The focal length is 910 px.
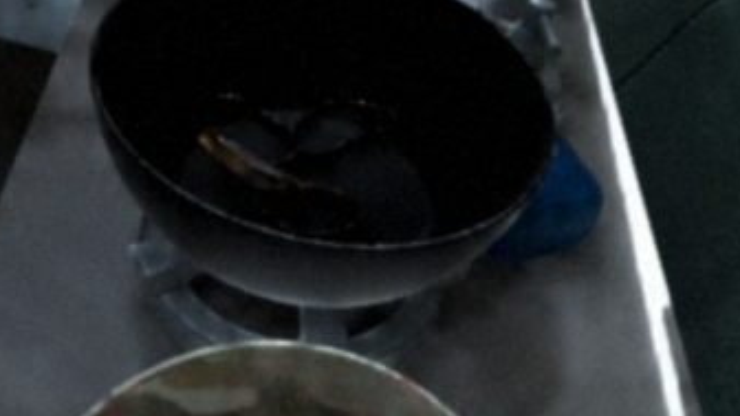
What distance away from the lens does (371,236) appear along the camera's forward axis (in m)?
0.367

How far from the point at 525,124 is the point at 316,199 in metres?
0.089

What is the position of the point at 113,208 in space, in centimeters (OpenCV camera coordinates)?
(-10.9, 0.0, 39.4)

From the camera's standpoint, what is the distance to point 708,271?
76.6cm

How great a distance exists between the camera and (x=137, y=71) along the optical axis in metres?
0.362

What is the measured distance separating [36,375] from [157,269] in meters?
0.056

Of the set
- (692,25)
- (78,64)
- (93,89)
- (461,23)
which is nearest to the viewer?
(93,89)

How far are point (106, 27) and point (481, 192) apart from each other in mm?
158

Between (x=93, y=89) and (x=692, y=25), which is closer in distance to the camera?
(x=93, y=89)

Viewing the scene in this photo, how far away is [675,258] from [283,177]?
552 mm

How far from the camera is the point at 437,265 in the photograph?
29.9cm

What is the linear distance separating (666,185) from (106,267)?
62.4 centimetres

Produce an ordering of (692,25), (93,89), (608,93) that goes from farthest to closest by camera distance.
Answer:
1. (692,25)
2. (608,93)
3. (93,89)

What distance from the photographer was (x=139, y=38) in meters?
0.360

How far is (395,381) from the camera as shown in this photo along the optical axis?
0.255 meters

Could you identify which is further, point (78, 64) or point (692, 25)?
point (692, 25)

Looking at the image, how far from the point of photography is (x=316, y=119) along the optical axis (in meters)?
0.405

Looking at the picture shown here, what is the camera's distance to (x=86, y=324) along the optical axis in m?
0.351

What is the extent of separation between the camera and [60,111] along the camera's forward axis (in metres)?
0.428

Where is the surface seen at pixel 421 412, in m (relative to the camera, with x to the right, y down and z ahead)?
(0.015, 0.058, 0.256)

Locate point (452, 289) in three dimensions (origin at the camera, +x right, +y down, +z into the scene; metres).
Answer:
(0.036, 0.036, 0.400)

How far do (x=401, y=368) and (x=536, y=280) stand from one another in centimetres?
8.6
